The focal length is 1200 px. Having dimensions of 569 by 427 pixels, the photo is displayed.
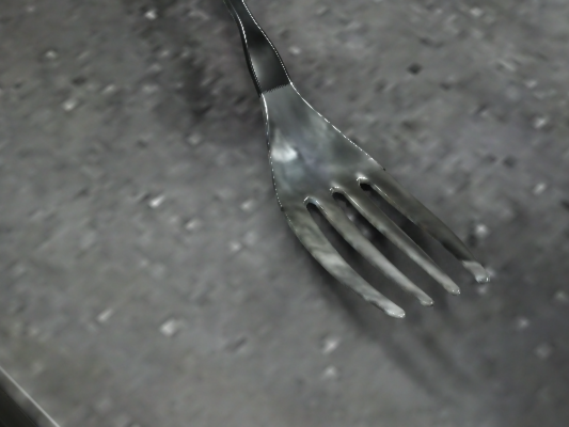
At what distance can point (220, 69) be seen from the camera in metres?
0.285

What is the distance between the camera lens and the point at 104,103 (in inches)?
10.99

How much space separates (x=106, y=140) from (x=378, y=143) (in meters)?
0.062

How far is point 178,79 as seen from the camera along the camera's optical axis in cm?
28.3

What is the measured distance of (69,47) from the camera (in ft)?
0.948

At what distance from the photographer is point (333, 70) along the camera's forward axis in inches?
11.18

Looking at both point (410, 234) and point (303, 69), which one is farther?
point (303, 69)

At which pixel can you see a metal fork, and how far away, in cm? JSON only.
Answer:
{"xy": [294, 156], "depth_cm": 26.7}

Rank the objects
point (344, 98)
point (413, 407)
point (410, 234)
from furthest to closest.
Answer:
point (344, 98), point (410, 234), point (413, 407)

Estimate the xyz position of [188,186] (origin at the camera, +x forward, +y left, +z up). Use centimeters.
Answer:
(26.5, 2.1, 0.6)

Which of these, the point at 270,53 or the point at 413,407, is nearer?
the point at 413,407

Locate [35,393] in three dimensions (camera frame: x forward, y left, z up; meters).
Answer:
(0.237, 0.049, -0.036)

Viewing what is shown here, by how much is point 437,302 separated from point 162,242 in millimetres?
60

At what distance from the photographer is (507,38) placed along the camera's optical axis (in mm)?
289

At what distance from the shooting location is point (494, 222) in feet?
0.850

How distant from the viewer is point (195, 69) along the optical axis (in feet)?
0.934

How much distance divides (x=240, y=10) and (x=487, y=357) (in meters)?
0.099

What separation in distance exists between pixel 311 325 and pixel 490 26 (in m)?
0.094
